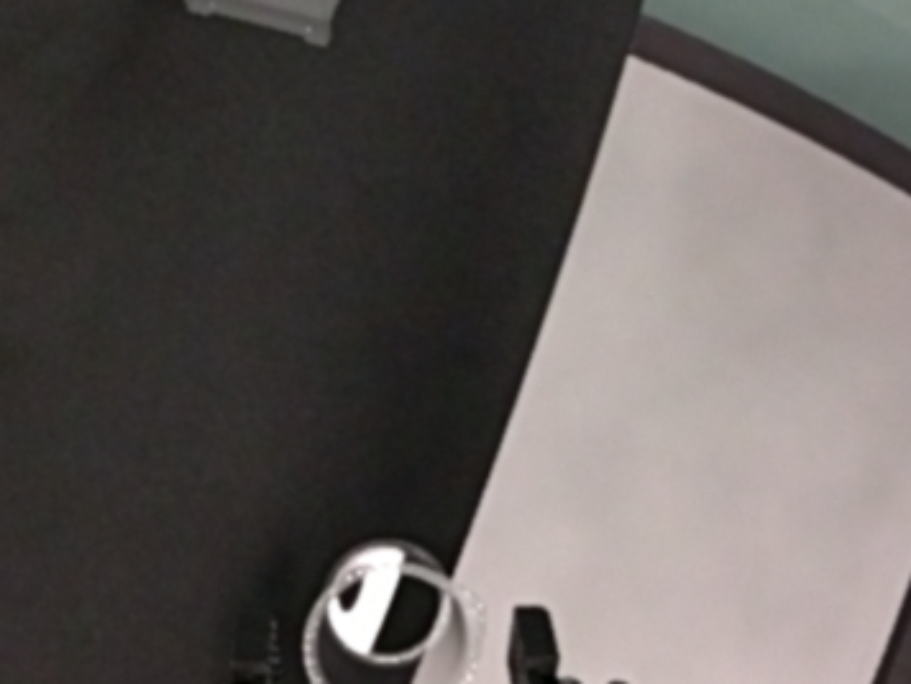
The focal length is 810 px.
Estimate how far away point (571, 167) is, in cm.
22.0
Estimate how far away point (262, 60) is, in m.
0.220
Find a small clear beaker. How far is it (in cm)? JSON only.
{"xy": [387, 634], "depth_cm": 21.9}
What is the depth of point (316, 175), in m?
0.220
